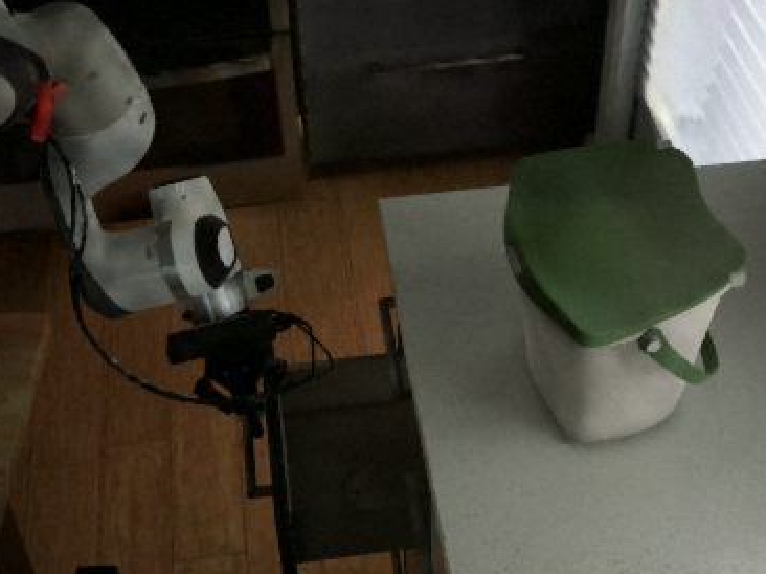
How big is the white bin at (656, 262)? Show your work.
Actual size ≈ 31.2 cm
Edge pixels: (603, 142), (660, 423)
Size in the image = √((660 - 603)² + (423 - 142)²) = 287 px
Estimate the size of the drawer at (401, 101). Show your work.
Actual size ≈ 64.7 cm
Edge pixels: (305, 112), (581, 81)
Size in the image = √((581 - 305)² + (112 - 81)²) = 278 px
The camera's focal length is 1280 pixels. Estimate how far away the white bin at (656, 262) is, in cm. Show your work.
Depth = focal length × actual size / size in the image = 1280 × 31.2 / 287 = 139.1 cm
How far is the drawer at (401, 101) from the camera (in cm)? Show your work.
Depth = focal length × actual size / size in the image = 1280 × 64.7 / 278 = 297.9 cm
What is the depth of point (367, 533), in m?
1.671
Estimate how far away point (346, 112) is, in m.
2.944
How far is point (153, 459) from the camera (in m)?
2.562
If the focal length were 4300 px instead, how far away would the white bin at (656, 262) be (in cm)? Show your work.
Depth = focal length × actual size / size in the image = 4300 × 31.2 / 287 = 467.5 cm
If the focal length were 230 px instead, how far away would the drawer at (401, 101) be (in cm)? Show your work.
Depth = focal length × actual size / size in the image = 230 × 64.7 / 278 = 53.5 cm
